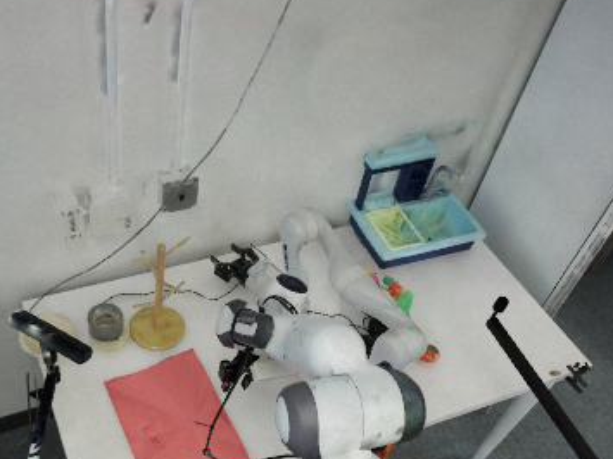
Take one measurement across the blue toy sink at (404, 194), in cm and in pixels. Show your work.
Actual size ≈ 42.6 cm
Edge pixels: (383, 140), (429, 258)
Apparent size = sqrt((429 - 383)^2 + (258 - 140)^2) = 127 px
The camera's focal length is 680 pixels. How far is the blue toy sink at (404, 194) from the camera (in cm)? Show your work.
Distance = focal length * actual size / apparent size = 680 * 42.6 / 127 = 228.1 cm
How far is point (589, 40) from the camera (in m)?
1.87
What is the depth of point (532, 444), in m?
2.72
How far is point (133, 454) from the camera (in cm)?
174.3
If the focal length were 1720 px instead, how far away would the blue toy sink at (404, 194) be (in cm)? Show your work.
Distance = focal length * actual size / apparent size = 1720 * 42.6 / 127 = 576.9 cm
